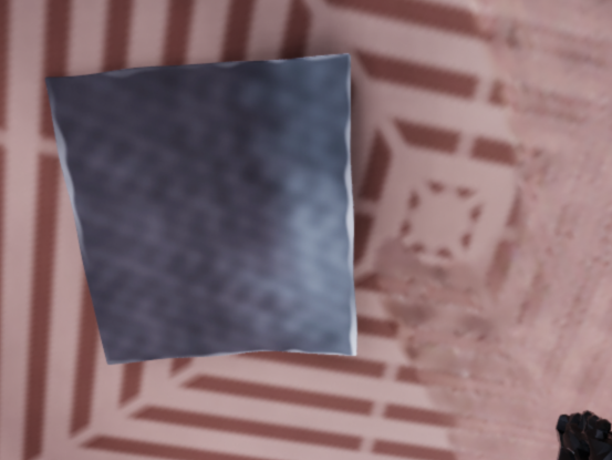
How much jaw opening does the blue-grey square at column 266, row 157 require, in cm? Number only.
6.8

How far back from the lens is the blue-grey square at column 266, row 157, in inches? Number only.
4.6

